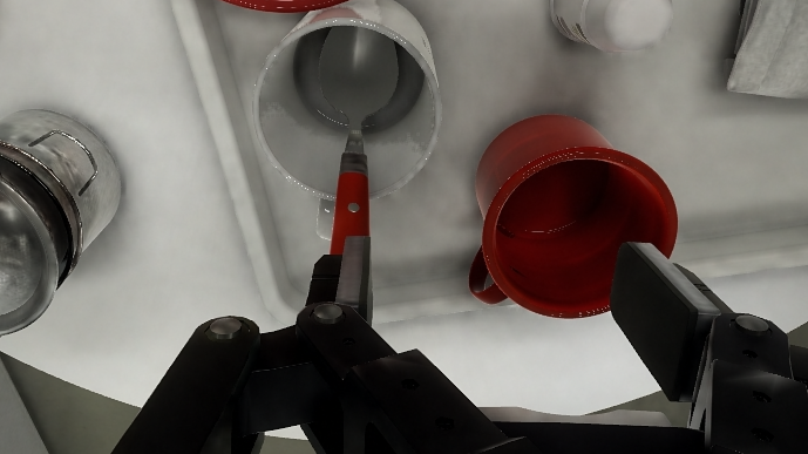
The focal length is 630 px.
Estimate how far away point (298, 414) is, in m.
0.117
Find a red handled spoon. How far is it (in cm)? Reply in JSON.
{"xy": [365, 86], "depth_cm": 32.8}
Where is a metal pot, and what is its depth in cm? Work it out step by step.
Location: (49, 139)
Edges: (16, 111), (100, 230)
Size in pixels = sqrt((100 - 16)^2 + (230 - 111)^2) = 146 px
Real size: about 8.4 cm
Distance = focal length * real size / size in pixels = 630 * 8.4 / 146 = 36.2 cm
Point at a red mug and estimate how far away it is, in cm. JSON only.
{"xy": [530, 249], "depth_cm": 37.1}
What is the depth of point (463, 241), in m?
0.394
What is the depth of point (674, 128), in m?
0.358
